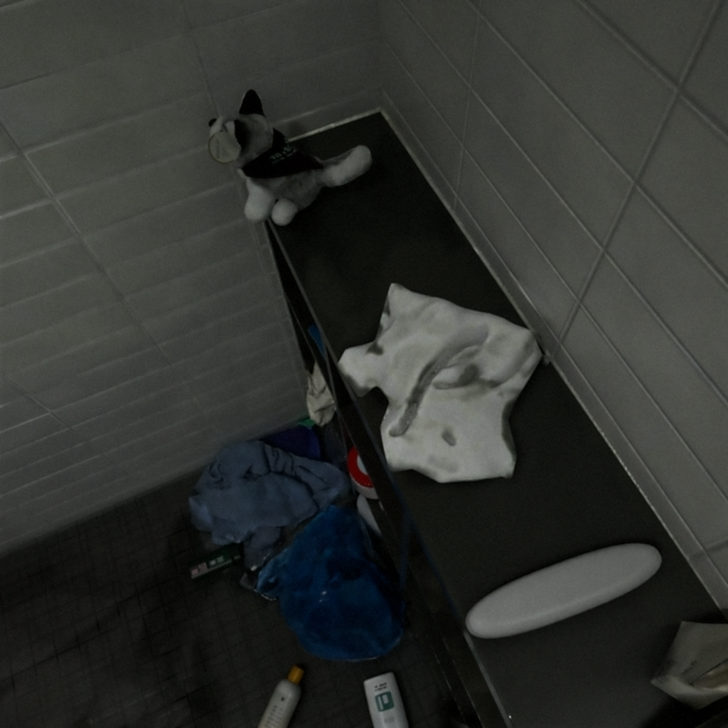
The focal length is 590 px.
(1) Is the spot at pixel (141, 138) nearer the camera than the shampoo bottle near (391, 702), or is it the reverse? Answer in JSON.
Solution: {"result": "spot at pixel (141, 138)"}
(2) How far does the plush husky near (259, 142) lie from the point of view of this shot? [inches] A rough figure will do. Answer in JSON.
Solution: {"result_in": 27}
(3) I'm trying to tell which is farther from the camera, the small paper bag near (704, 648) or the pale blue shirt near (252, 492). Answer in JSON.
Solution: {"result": "pale blue shirt"}
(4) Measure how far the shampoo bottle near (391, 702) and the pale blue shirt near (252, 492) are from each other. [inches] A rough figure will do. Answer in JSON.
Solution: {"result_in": 21}
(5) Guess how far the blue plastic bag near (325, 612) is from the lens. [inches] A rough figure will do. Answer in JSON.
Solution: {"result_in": 45}
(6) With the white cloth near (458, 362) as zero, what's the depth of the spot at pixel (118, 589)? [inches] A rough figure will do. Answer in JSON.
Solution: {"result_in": 32}
